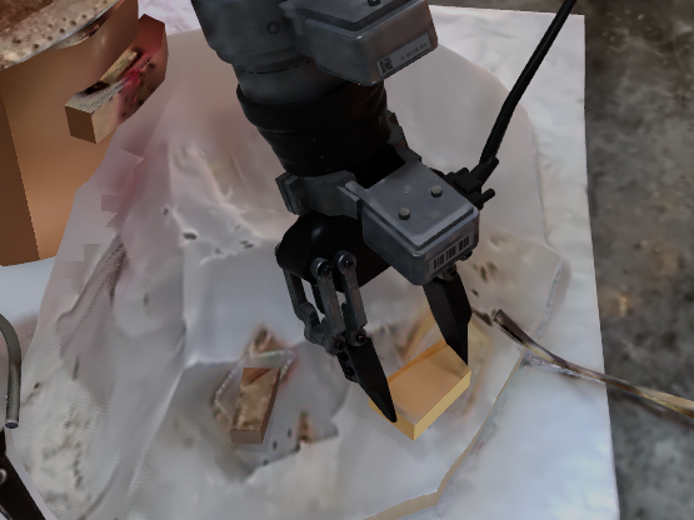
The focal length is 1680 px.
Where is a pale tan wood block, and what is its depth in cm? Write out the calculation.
Position in the image: (419, 391)
Endpoints: (401, 367), (443, 409)
Apparent span = √((443 - 401)² + (409 - 367)²) = 59 px
True span ≈ 3.2 cm
Depth = focal length · true span / apparent span = 1680 · 3.2 / 59 = 91.1 cm
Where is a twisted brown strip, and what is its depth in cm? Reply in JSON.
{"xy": [685, 409], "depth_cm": 98.1}
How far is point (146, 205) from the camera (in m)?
0.929
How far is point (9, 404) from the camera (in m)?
0.939
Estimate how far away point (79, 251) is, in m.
0.949
